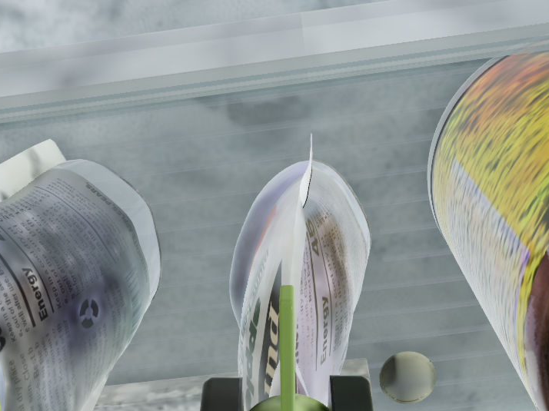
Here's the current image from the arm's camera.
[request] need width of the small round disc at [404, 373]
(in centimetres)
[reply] Side to side, the width of the small round disc at [404, 373] is about 1.9 centimetres.
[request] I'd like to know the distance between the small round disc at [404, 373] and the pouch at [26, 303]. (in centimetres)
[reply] The distance from the small round disc at [404, 373] to the pouch at [26, 303] is 13.9 centimetres.
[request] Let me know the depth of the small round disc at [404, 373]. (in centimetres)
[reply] In camera coordinates, the small round disc at [404, 373] has a depth of 29.1 centimetres.
